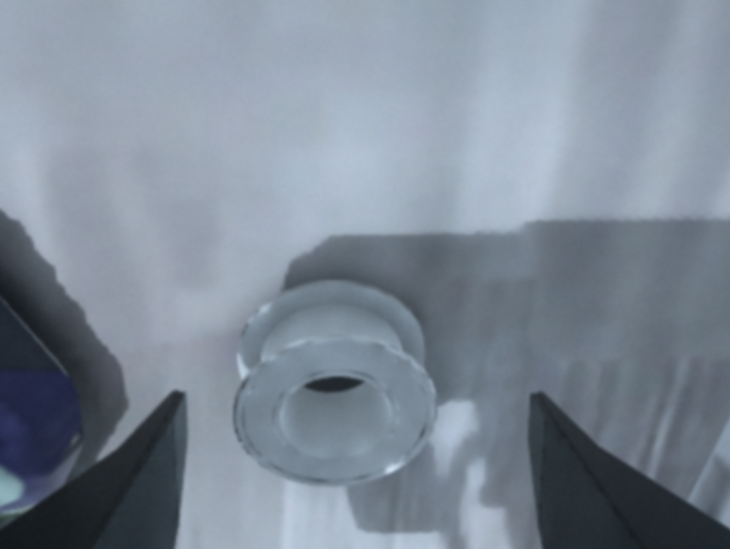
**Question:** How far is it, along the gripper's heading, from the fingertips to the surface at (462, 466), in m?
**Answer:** 0.044 metres

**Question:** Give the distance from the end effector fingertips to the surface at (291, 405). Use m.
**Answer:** 0.026 metres

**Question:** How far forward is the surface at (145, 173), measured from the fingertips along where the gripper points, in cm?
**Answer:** 1.1 centimetres

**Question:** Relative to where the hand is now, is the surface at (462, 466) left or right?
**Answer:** right

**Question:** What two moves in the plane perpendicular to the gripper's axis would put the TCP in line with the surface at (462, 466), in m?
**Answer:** right by 0.030 metres / down by 0.028 metres

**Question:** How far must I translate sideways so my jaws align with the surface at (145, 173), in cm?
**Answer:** left by 4.6 centimetres

